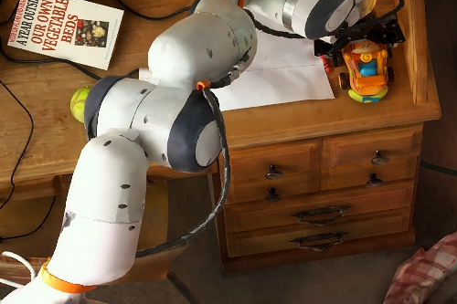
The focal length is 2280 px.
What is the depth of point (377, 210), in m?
4.253
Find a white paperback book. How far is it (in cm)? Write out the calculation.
Pixel: (96, 33)
Opposite edges: (15, 15), (116, 40)
Size in pixels = √((116 − 15)² + (40 − 15)²) = 104 px
Physical size ≈ 17.8 cm
Depth = focal length × physical size ÷ size in pixels = 2280 × 17.8 ÷ 104 = 390.2 cm
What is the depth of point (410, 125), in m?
3.860
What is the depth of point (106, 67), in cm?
383.6
